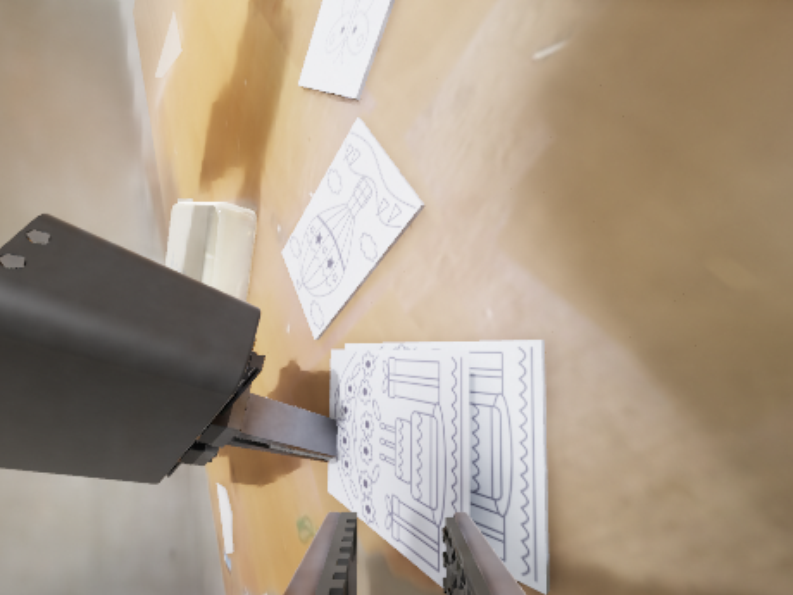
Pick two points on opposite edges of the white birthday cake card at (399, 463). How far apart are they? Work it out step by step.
Actual size ≈ 9.4 cm
Endpoints: (399, 350), (399, 551)
Size in pixels = 551 − 350 = 201 px
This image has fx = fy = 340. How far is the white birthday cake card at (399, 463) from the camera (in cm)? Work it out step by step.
Depth = focal length × actual size ÷ size in pixels = 340 × 9.4 ÷ 201 = 15.9 cm
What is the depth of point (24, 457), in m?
0.155
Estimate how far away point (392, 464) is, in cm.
16.4
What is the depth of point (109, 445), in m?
0.151
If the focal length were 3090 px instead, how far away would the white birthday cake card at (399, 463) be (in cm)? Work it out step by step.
Depth = focal length × actual size ÷ size in pixels = 3090 × 9.4 ÷ 201 = 144.5 cm
